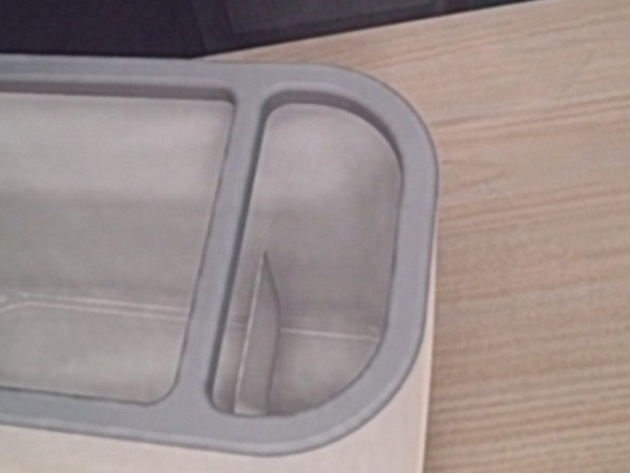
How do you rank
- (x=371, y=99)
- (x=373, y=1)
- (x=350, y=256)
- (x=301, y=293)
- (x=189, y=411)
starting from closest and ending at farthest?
(x=189, y=411)
(x=371, y=99)
(x=350, y=256)
(x=301, y=293)
(x=373, y=1)

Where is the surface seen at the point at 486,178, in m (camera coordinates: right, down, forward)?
(0.054, -0.018, 0.296)

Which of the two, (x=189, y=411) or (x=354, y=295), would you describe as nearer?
(x=189, y=411)

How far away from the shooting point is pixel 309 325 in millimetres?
274

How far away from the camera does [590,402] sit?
0.848ft

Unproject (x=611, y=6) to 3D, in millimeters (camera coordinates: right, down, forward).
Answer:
(101, -79, 324)

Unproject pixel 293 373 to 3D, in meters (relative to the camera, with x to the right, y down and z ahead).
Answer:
(-0.006, 0.040, 0.269)

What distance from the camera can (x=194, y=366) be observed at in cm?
15.3

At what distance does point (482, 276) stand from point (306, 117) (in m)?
0.11

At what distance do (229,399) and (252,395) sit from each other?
25 millimetres

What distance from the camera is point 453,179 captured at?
0.30m

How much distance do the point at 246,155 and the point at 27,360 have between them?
0.466 ft

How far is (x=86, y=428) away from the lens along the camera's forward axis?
0.15 meters

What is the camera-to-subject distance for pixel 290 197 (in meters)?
0.22

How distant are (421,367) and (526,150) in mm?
152

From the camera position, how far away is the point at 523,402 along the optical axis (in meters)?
0.26

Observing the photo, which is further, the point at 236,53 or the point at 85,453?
the point at 236,53

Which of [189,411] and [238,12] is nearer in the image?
[189,411]

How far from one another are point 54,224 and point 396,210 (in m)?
0.10

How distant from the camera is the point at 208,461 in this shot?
0.16 metres

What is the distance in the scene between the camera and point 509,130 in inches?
11.97

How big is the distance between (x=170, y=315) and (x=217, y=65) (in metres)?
0.12

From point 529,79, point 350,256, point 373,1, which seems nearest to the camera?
point 350,256
